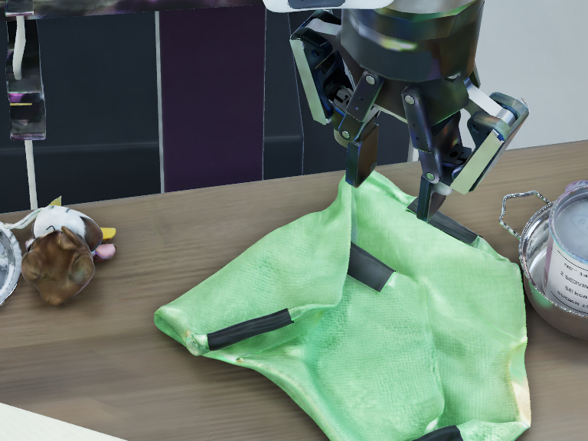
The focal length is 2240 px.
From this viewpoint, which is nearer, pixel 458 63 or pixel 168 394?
pixel 458 63

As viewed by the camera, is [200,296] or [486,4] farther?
[486,4]

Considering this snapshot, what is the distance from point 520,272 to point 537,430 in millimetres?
108

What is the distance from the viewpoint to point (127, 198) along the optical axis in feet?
4.60

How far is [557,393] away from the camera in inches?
51.50

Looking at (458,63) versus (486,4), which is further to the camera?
(486,4)

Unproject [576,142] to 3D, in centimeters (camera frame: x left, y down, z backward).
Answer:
(-18.2, -5.0, -144.2)

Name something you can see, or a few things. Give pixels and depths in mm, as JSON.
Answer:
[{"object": "silver pot", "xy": [531, 233], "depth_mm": 1357}, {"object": "brown white plush toy", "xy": [59, 263], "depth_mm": 1328}]

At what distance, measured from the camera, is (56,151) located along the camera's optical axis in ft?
6.68

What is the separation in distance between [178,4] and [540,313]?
0.31 metres

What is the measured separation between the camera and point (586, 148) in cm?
143.9

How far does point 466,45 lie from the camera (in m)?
1.18

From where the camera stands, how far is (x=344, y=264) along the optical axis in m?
1.34

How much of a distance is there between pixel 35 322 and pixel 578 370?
0.32 m

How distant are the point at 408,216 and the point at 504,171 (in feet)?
0.28

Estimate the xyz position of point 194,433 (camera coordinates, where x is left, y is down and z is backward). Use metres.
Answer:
(0.057, 0.122, -1.282)

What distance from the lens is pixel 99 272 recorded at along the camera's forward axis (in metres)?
1.36

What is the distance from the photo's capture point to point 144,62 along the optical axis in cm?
211.2
